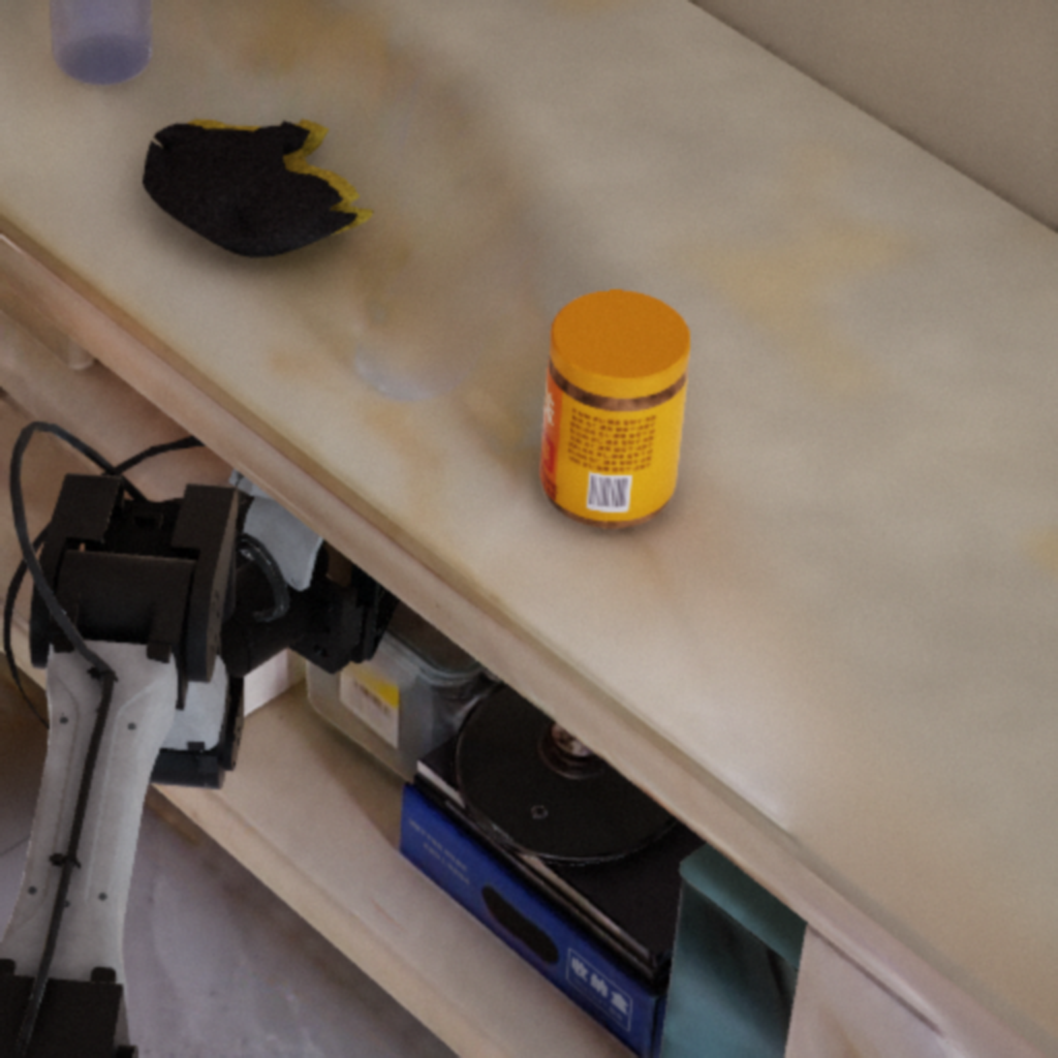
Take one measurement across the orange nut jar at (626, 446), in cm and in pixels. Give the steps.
Actual size ≈ 7.6 cm
Edges: (541, 438), (679, 451)
Size in pixels = √((679 - 541)² + (451 - 438)²) = 139 px
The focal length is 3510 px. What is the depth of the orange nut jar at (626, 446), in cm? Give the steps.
Depth = focal length × actual size / size in pixels = 3510 × 7.6 / 139 = 191.9 cm
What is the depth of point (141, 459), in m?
2.153
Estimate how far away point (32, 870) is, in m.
1.681
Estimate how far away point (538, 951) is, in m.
2.165
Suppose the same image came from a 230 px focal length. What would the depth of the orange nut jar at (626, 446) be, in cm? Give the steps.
Depth = focal length × actual size / size in pixels = 230 × 7.6 / 139 = 12.6 cm
